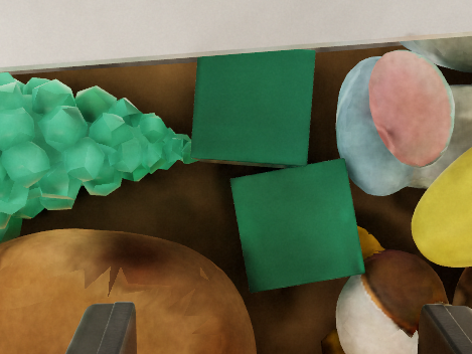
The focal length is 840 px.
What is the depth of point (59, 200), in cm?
21.9
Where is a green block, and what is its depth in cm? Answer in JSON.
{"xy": [303, 210], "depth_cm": 21.0}
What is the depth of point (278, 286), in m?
0.210
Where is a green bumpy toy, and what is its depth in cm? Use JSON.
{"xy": [35, 162], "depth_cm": 20.5}
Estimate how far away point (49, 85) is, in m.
0.212
